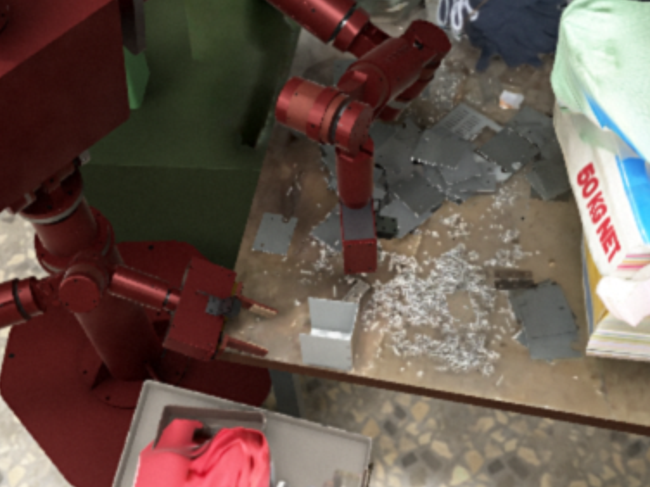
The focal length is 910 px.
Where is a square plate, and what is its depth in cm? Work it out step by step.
Position in the image: (505, 144)
Edge pixels: (491, 138), (526, 162)
Span in the image = √((526 − 491)² + (162 − 138)²) = 42 px
Actual span ≈ 7.2 cm
Distance from the camera = focal length × actual span ÷ span in the image = 910 × 7.2 ÷ 42 = 156.0 cm
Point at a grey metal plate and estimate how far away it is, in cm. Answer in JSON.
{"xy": [268, 234], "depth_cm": 151.3}
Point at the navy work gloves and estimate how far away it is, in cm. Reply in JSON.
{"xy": [531, 12], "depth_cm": 158.3}
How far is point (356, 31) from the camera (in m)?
1.27
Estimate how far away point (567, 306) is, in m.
1.36
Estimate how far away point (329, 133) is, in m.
1.06
